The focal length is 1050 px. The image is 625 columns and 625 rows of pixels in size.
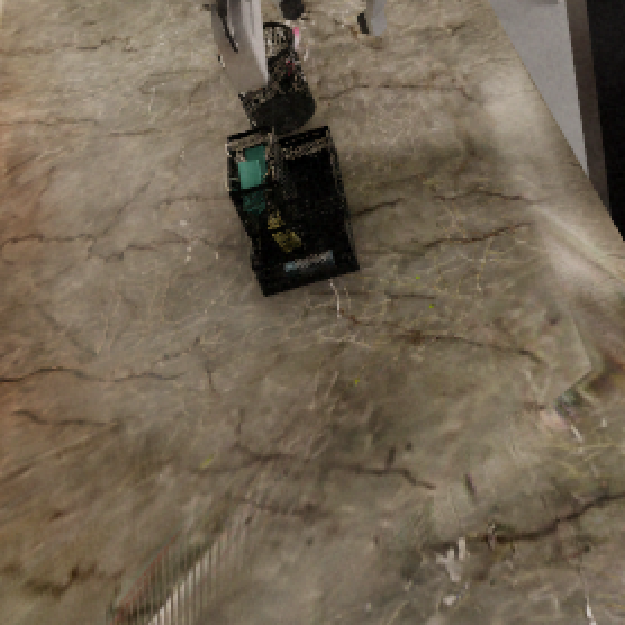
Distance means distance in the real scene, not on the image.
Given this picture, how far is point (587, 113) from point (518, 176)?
54.8cm

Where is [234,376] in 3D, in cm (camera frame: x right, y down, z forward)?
(-7.2, 6.0, 99.9)

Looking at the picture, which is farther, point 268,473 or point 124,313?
point 124,313

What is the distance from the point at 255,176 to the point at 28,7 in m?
0.833

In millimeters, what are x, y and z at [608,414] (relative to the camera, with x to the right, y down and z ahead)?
(242, 84, 843)

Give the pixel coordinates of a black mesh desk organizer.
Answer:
(322, 216)

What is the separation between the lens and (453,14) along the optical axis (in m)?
1.339

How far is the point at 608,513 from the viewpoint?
0.781 m

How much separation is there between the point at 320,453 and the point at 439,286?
0.210m

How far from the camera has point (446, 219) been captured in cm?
106.8

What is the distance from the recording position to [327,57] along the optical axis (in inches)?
53.21

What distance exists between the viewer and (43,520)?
3.099 feet

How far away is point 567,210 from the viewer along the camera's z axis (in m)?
1.025

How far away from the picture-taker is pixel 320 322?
1.016m

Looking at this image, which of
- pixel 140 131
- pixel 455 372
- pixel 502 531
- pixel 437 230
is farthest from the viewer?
pixel 140 131

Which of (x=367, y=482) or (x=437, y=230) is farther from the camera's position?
(x=437, y=230)

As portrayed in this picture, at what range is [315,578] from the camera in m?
0.820

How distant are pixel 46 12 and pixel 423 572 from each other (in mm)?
1212
